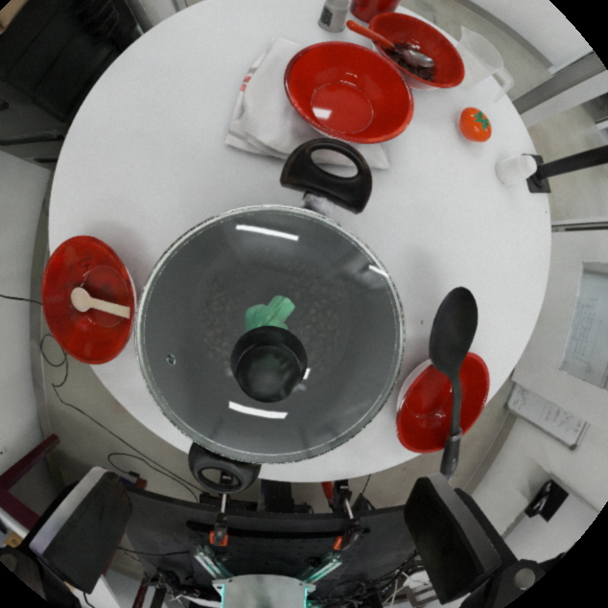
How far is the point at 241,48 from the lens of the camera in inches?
10.42

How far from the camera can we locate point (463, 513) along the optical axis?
0.043 metres

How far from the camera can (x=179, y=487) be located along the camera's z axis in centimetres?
117.5

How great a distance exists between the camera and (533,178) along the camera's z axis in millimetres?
337

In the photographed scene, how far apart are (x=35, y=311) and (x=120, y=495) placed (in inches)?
61.16

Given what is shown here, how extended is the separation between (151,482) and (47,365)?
89.4 cm

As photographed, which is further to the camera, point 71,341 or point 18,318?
point 18,318

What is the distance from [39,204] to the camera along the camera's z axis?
29.59 inches

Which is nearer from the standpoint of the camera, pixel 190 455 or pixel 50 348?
pixel 190 455

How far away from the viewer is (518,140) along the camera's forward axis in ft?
1.099

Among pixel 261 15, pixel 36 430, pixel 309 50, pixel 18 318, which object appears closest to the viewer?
pixel 309 50

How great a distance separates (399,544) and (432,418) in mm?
307

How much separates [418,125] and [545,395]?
1538 mm

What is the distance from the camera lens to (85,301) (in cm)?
27.9

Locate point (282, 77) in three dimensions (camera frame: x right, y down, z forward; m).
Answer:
(-0.021, -0.298, 0.267)

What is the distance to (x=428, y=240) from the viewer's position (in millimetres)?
341

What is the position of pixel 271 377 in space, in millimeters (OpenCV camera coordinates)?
(-21, 49, 175)
